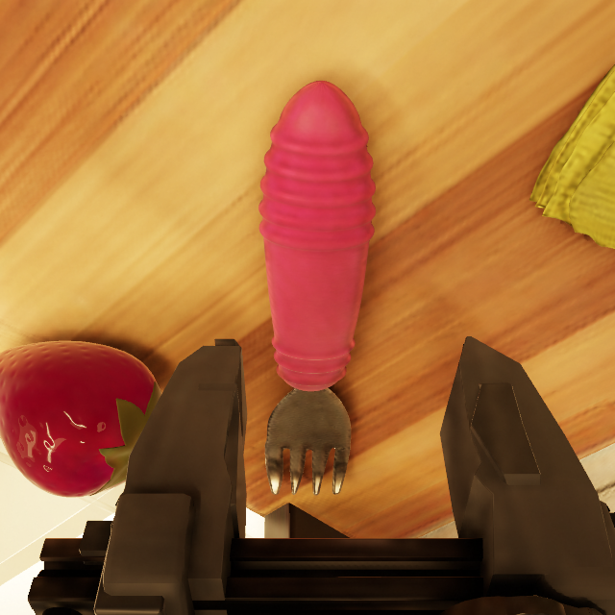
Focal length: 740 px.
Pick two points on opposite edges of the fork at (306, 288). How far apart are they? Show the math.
Actual size ~ 2.1 cm
Opposite edges: (268, 288), (362, 288)
Size in the image = 362 - 268 = 94 px
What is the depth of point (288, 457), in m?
0.228
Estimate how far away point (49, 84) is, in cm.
14.5
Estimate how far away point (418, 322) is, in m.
0.190
